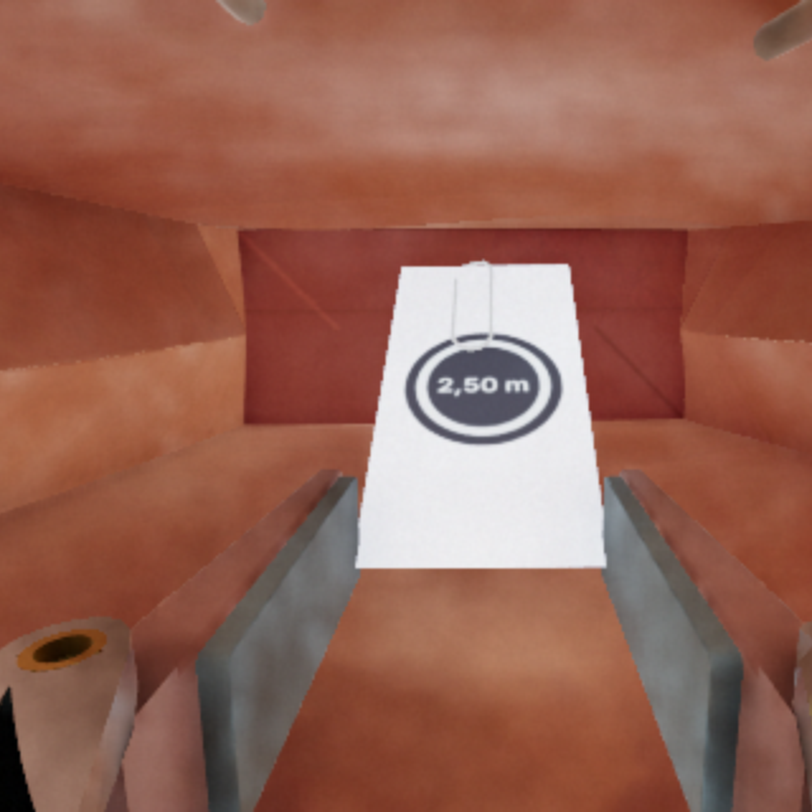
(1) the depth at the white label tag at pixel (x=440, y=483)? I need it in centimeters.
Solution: 12.9 centimeters
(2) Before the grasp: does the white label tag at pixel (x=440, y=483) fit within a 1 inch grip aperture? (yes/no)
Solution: no
